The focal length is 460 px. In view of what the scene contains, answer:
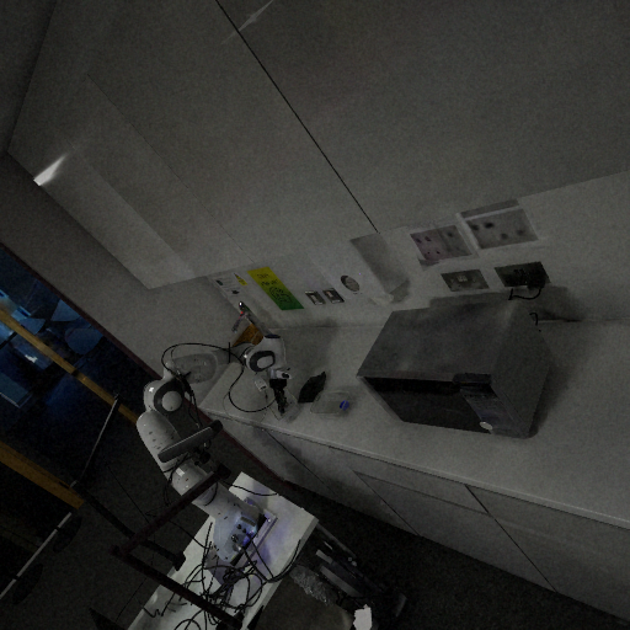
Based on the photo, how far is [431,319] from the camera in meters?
1.417

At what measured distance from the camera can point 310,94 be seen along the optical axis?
0.940 metres

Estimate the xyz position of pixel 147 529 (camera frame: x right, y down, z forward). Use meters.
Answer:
(-0.448, 0.573, 1.236)

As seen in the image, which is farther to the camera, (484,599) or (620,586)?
(484,599)

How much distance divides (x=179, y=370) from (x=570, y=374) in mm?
1224

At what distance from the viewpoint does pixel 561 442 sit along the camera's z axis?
1.165 meters

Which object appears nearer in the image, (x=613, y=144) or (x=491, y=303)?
(x=613, y=144)

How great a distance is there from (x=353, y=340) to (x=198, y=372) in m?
0.732

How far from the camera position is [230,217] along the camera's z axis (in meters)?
1.463

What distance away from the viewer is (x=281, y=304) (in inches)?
94.69

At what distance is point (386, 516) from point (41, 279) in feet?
6.511

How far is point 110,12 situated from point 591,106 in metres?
1.052

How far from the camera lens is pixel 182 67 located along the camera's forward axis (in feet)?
3.532

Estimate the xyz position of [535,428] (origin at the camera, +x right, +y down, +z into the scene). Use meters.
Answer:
(0.589, 0.303, 1.235)

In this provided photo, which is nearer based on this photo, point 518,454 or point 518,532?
point 518,454

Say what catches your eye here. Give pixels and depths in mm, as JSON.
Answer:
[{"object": "clear container", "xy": [327, 399], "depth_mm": 1876}, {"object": "wall panel", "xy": [266, 149], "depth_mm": 1137}, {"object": "microwave", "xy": [443, 377], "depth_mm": 1210}]

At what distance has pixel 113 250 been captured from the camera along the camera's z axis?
2.279 meters

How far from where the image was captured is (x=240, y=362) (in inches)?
73.35
